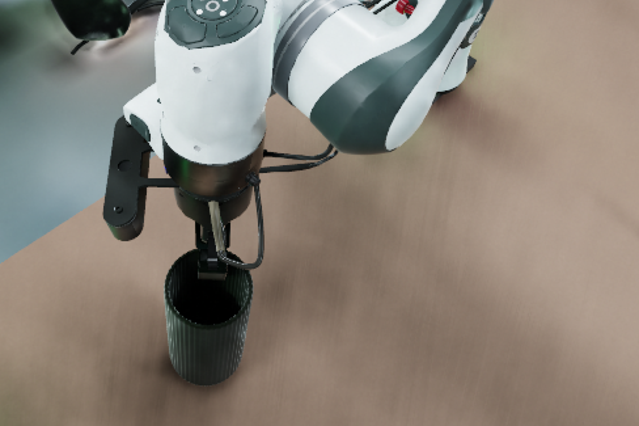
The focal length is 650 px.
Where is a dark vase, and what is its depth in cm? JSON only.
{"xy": [215, 306], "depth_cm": 83.4}
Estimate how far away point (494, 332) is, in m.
0.897
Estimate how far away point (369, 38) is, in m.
0.471
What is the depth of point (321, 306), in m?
0.897
